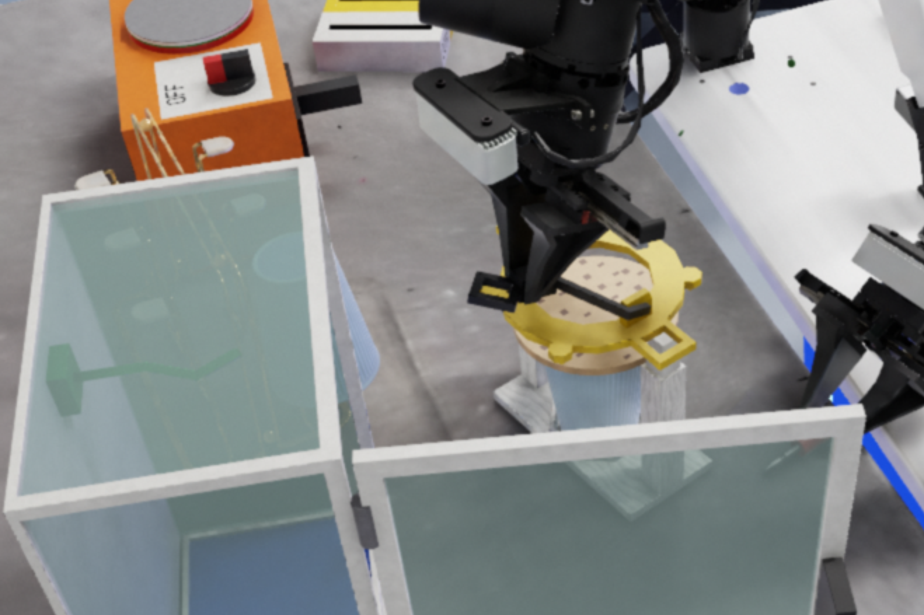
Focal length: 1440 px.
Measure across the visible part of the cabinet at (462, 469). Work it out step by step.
Physical size ≈ 38.2 cm
Opposite edges: (12, 530), (864, 415)
Apparent size = sqrt((864 - 12)^2 + (530 - 415)^2) = 860 px
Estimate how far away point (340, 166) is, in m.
1.30
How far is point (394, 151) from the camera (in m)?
1.31
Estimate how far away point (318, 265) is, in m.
0.73
